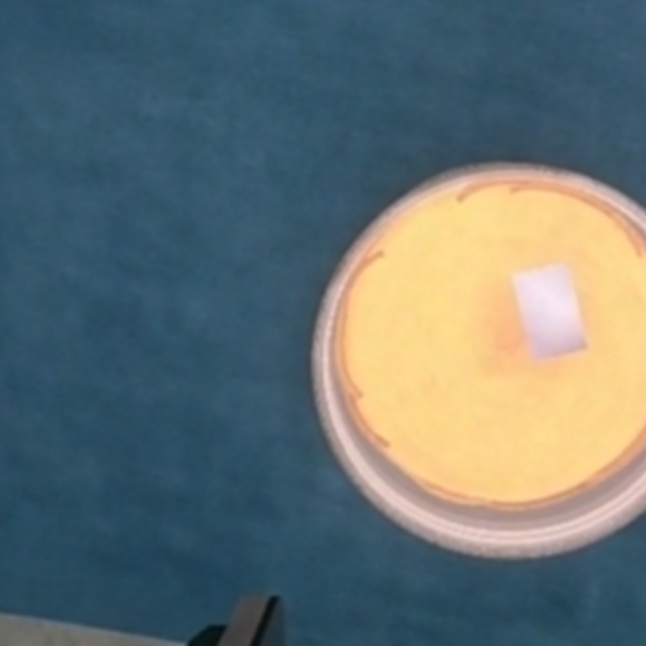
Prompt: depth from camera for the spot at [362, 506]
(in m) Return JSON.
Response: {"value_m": 0.272}

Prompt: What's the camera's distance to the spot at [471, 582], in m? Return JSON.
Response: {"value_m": 0.272}

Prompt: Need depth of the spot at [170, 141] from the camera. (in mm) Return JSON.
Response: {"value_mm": 260}

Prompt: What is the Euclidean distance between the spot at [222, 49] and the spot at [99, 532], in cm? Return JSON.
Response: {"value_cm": 14.3}

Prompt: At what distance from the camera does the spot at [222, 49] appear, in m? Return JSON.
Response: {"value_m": 0.253}

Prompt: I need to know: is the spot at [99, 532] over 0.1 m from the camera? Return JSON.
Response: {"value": true}

